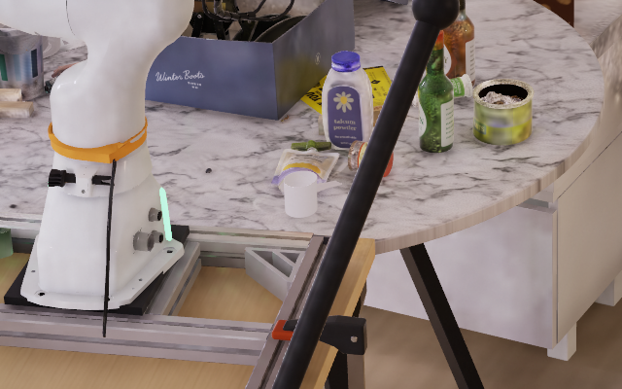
Determine the additional camera distance of the spot at <589, 380> over the green bottle @ <434, 101>. Answer in a sentence.
The spot at <589, 380> sits deeper in the scene than the green bottle @ <434, 101>, by 2.9 feet.
Determine the additional camera distance of the open can @ <514, 96> over the spot at <98, 352>. Answer in a sentence.
The open can @ <514, 96> sits deeper in the scene than the spot at <98, 352>, by 1.9 feet.
Determine the additional camera distance of the spot at <481, 226> over the spot at <82, 128>. Answer in a sentence.
The spot at <481, 226> sits deeper in the scene than the spot at <82, 128>, by 4.1 feet.
Determine the additional camera distance of the spot at <216, 118> over the spot at <321, 274>. Answer in a sentence.
The spot at <216, 118> sits deeper in the scene than the spot at <321, 274>, by 3.1 feet.
What distance separates the spot at <252, 77> from the camera? Answer in a sentence.
The spot at <252, 77> appears at a camera distance of 11.3 feet.
What distance separates the open can @ <514, 96> from the green bottle @ <434, 101>? Answer in a sentence.
The green bottle @ <434, 101> lies at a distance from the open can @ <514, 96> of about 0.5 feet.
How much distance lies between the spot at <252, 77> and the spot at <98, 352>, point to point? Answer in a sentence.
The spot at <252, 77> and the spot at <98, 352> sit about 2.4 feet from each other.
Find the real distance, not the image one, between the spot at <321, 274> and the spot at <589, 380>. Answer in a sentence.
A string stretched from the spot at <321, 274> to the spot at <589, 380> would measure 5.7 feet.
